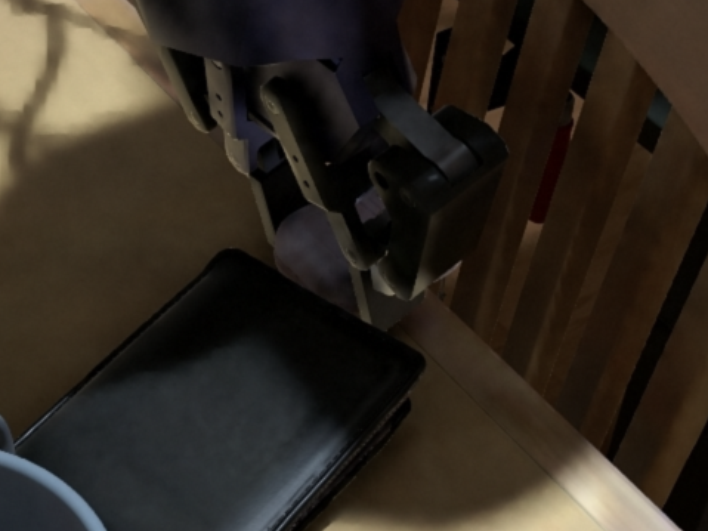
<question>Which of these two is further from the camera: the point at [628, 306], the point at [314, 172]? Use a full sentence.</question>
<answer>Looking at the point at [628, 306] and the point at [314, 172], the one further back is the point at [628, 306].</answer>
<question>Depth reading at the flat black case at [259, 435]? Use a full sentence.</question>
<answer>The distance from the camera to the flat black case at [259, 435] is 0.346 m.</answer>
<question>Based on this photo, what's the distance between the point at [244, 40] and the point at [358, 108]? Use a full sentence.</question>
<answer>From the point at [244, 40] to the point at [358, 108] it is 0.035 m.</answer>
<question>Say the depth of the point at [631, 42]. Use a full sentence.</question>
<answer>The camera sees the point at [631, 42] at a depth of 0.446 m.</answer>
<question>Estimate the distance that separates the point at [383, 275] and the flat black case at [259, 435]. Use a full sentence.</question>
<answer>distance from the point at [383, 275] to the flat black case at [259, 435] is roughly 0.057 m</answer>
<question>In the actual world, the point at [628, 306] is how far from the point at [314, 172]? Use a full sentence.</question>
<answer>The Euclidean distance from the point at [628, 306] to the point at [314, 172] measures 0.166 m.</answer>
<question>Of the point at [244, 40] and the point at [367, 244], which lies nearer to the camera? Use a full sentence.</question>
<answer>Looking at the point at [244, 40] and the point at [367, 244], the camera sits closer to the point at [244, 40].</answer>
